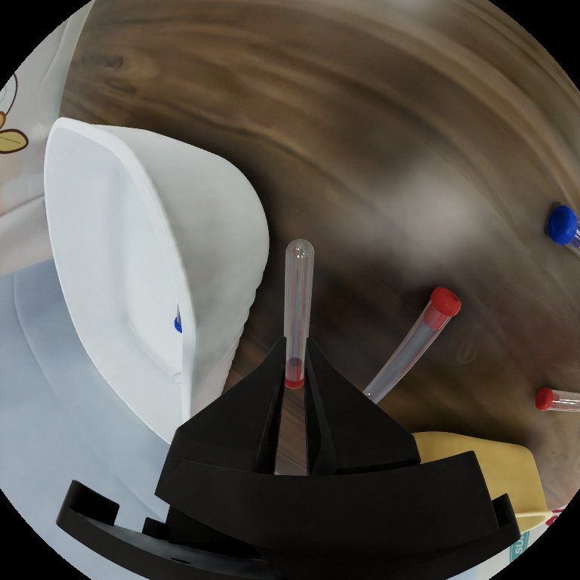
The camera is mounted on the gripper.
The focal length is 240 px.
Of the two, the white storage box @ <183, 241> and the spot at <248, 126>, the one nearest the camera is the white storage box @ <183, 241>.
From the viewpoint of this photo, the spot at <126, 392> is 0.19 m away.
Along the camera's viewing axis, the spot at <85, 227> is 0.14 m out.
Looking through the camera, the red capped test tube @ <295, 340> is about 0.11 m away.
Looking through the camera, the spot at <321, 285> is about 0.11 m away.
